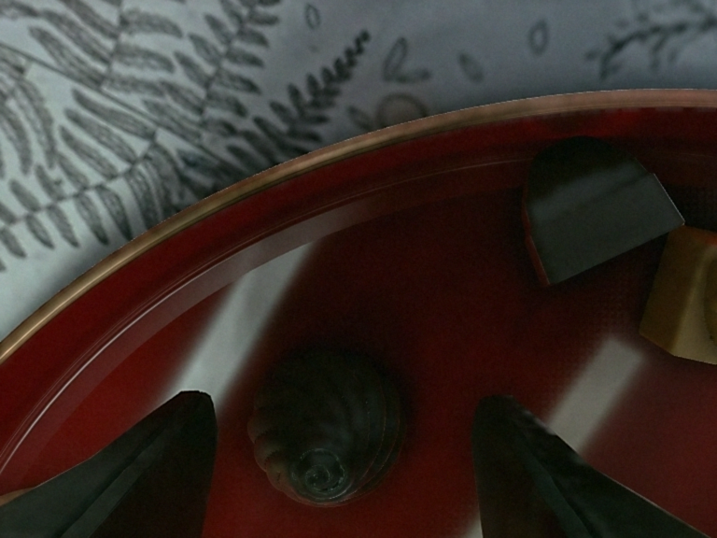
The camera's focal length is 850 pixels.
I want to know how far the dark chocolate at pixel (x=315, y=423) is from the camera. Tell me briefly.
About 5.7 inches.
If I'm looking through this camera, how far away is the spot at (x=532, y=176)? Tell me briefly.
Looks like 5.5 inches.
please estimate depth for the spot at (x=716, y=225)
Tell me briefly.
About 6.1 inches from the camera.
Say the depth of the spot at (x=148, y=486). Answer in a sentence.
The camera is 4.2 inches from the spot at (x=148, y=486).
